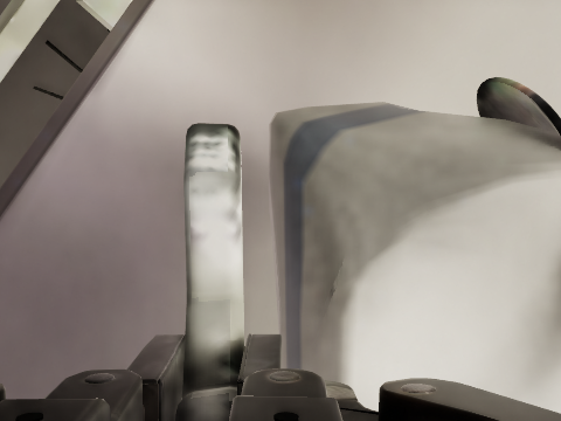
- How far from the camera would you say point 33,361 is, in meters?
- About 0.286 m.
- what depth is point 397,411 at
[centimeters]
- 9.0 cm from the camera.
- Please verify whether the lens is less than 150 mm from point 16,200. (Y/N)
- N.
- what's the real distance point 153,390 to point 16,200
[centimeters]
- Straight line: 18.6 cm.
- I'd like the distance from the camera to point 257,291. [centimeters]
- About 34.1 cm from the camera.
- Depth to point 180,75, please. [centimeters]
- I'd say 29.5 cm.
